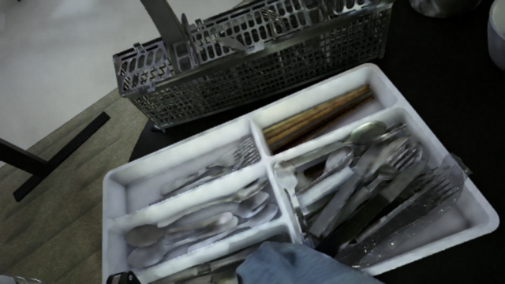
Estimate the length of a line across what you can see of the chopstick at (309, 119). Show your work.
Physical size ≈ 19.8 cm
Edges: (267, 143), (369, 87)
Size in pixels = √((369 − 267)² + (143 − 87)²) = 116 px
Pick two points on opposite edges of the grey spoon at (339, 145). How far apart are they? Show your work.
Physical size ≈ 15.0 cm
Edges: (294, 167), (385, 124)
Size in pixels = √((385 − 294)² + (167 − 124)²) = 101 px
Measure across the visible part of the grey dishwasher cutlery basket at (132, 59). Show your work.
Physical size ≈ 42.7 cm
Edges: (114, 65), (355, 65)
Size in pixels = 355 − 114 = 241 px
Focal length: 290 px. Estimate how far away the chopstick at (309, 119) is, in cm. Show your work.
Depth = focal length × physical size ÷ size in pixels = 290 × 19.8 ÷ 116 = 49.5 cm
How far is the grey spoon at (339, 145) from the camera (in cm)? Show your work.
Depth = focal length × physical size ÷ size in pixels = 290 × 15.0 ÷ 101 = 43.1 cm
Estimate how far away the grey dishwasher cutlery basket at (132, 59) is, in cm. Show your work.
Depth = focal length × physical size ÷ size in pixels = 290 × 42.7 ÷ 241 = 51.4 cm
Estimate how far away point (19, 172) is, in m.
1.719
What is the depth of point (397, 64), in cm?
51.0
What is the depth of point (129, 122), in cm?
167.4
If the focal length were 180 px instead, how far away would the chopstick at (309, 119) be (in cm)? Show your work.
Depth = focal length × physical size ÷ size in pixels = 180 × 19.8 ÷ 116 = 30.7 cm
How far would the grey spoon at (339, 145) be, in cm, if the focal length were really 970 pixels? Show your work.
Depth = focal length × physical size ÷ size in pixels = 970 × 15.0 ÷ 101 = 144.1 cm
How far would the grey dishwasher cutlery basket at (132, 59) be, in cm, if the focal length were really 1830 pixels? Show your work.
Depth = focal length × physical size ÷ size in pixels = 1830 × 42.7 ÷ 241 = 324.2 cm
